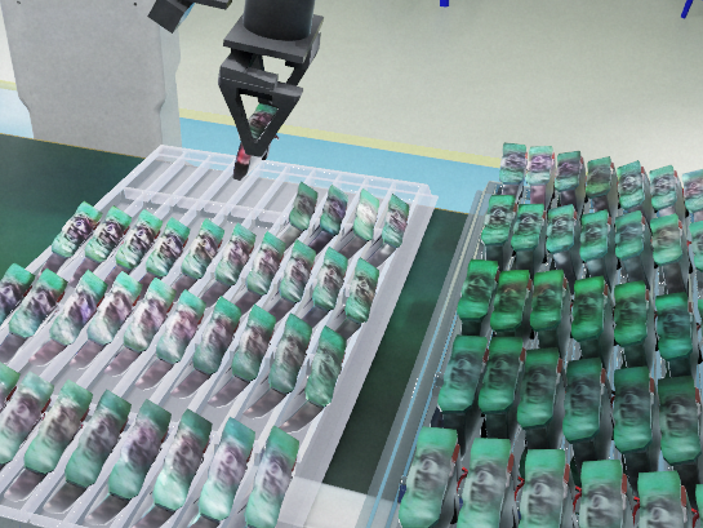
From the camera, how far is the green circuit board at pixel (212, 233) in mm?

It's roughly 776 mm from the lens.

What's the distance to the point at (154, 76) from the camera position in mm?

I'd say 1090 mm.

Estimate the camera's range to the point at (554, 344). [mm]

Its depth is about 588 mm.

